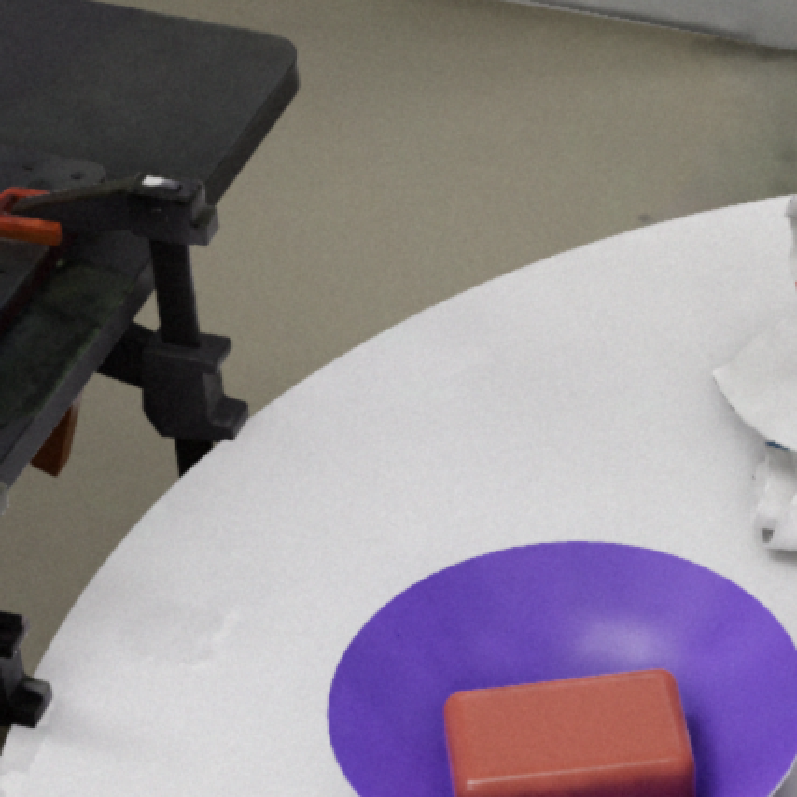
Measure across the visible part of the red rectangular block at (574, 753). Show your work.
True size ≈ 10.0 cm
Edges: (450, 769), (690, 740)
Size in the image = √((690 − 450)² + (769 − 740)²) = 242 px
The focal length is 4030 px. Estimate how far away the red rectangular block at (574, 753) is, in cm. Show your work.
Distance from the camera = focal length × true size ÷ size in the image = 4030 × 10.0 ÷ 242 = 166.5 cm
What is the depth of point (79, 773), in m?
1.726
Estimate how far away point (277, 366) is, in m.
3.121
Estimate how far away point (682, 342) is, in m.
1.943
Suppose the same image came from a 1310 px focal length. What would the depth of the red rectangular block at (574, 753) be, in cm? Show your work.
Distance from the camera = focal length × true size ÷ size in the image = 1310 × 10.0 ÷ 242 = 54.1 cm
